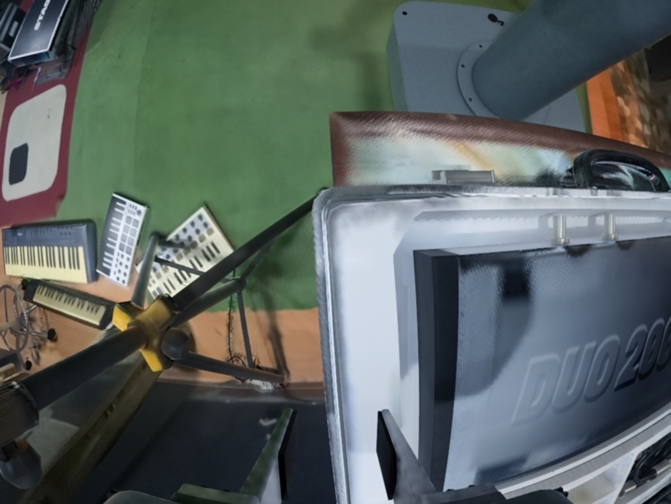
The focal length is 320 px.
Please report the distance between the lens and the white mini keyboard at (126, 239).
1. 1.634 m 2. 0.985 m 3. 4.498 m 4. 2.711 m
2.
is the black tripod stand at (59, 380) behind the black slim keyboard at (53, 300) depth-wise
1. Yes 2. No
2.
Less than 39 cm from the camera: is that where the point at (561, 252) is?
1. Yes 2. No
1.
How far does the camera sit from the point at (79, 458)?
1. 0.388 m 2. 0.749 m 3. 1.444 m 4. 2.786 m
1.
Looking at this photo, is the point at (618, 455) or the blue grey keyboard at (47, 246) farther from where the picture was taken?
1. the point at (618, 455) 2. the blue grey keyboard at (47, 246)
2.
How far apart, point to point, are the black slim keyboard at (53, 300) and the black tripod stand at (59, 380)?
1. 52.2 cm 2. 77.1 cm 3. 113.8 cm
3.
